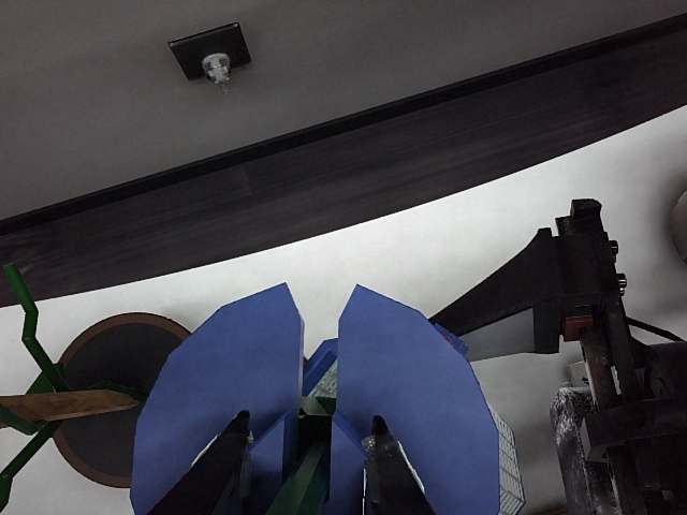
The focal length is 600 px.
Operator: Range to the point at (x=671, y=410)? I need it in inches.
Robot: Estimated at 6.8 in.
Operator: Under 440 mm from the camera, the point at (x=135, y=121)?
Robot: No
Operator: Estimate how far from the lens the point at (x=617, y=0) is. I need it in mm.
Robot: 929 mm.
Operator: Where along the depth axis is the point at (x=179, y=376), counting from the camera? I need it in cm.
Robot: Roughly 11.9 cm.
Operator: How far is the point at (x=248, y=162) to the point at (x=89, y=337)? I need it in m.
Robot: Best guess: 0.798 m.
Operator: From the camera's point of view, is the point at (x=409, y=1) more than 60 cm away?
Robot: Yes
